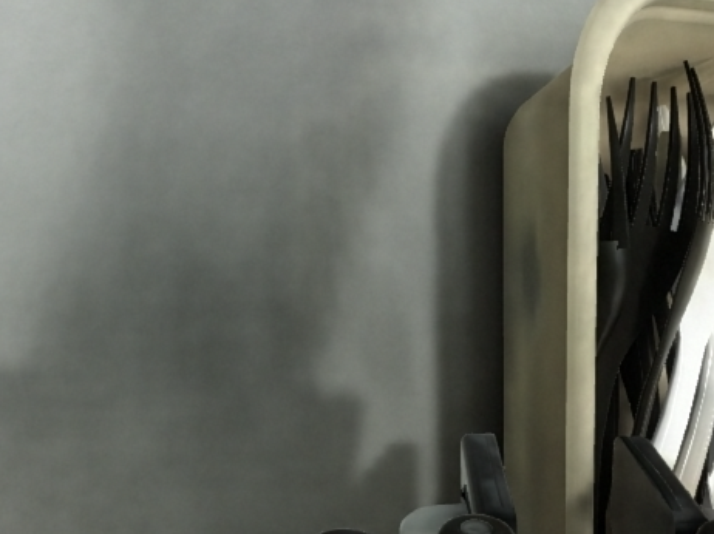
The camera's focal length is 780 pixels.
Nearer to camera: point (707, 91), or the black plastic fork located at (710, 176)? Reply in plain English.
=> The black plastic fork located at (710, 176), I think.
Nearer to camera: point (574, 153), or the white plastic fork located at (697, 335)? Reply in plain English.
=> Point (574, 153), I think.
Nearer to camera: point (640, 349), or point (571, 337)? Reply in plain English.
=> Point (571, 337), I think.
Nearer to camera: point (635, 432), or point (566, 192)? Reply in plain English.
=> Point (566, 192), I think.
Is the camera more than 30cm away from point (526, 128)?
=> no
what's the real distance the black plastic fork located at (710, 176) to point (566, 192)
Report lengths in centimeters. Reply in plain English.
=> Roughly 5.1cm.
